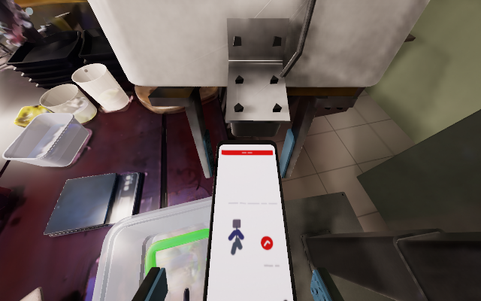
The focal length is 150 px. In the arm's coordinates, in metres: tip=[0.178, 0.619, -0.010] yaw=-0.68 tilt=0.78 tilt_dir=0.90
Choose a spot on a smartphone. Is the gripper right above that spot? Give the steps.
Smartphone: pixel (253, 217)
Spot straight below the gripper: (239, 270)
Error right in the picture ≈ 0.014 m
Error up in the picture ≈ 0.041 m
Picture right, in the arm's axes = (cos(yaw), sin(yaw)) = (cos(-0.68), sin(-0.68)) = (0.778, -0.629)
Picture up, in the arm's axes = (-sin(yaw), cos(yaw)) = (0.629, 0.778)
Move = error right × picture right + error up × picture up = 0.014 × (0.778, -0.629) + 0.041 × (0.629, 0.778) = (0.037, 0.023) m
Target = tip + move = (0.178, 0.619) + (0.037, 0.023) = (0.215, 0.642) m
Distance to move = √(0.037² + 0.023²) = 0.044 m
Lined up (within 0.02 m)? 0.044 ≥ 0.02, so no
